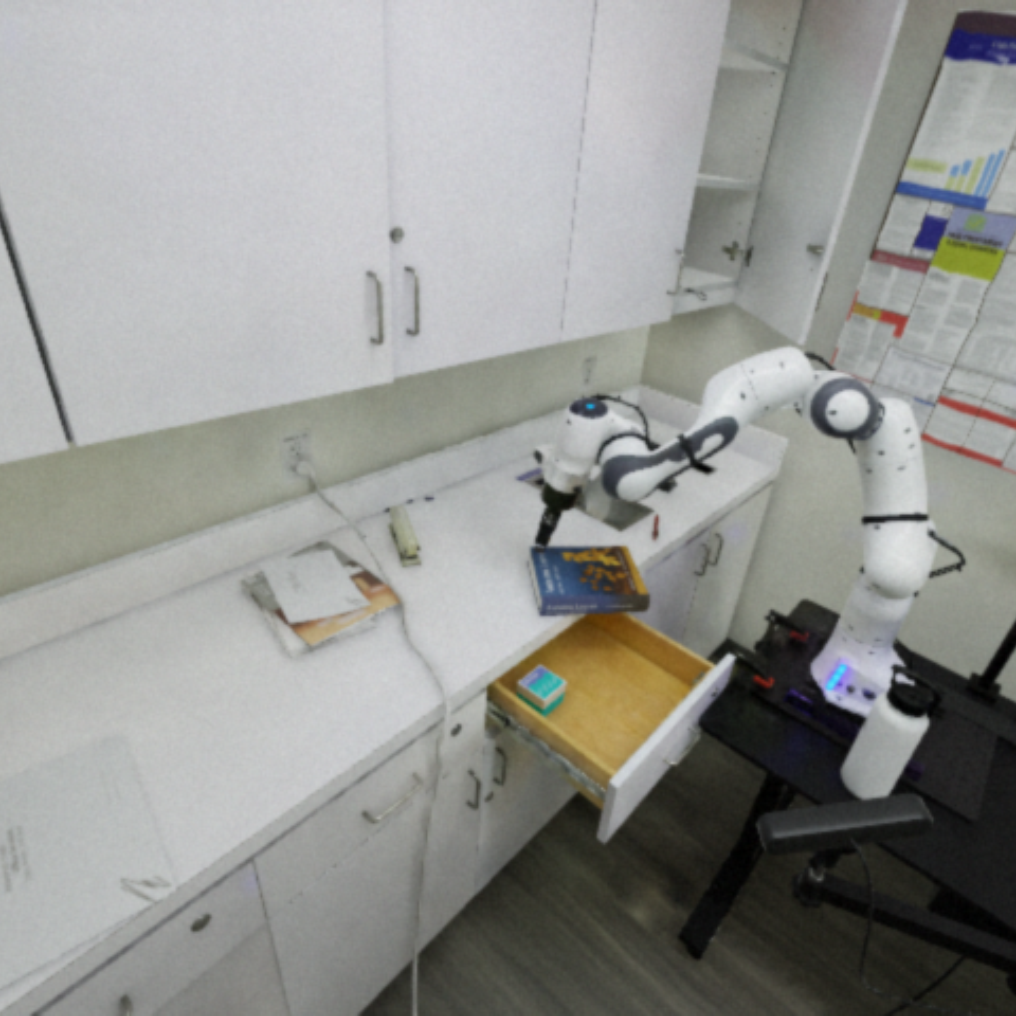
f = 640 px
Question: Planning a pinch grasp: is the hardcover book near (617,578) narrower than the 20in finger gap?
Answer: yes

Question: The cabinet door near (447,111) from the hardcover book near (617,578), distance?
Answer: 36.3in

